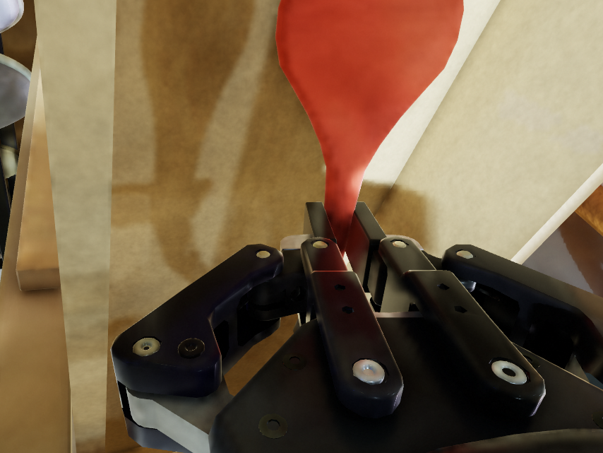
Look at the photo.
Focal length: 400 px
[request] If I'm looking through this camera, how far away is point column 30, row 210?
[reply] 0.239 meters
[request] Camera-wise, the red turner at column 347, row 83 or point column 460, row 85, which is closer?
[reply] the red turner at column 347, row 83
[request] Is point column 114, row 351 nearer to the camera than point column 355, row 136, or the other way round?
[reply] point column 114, row 351
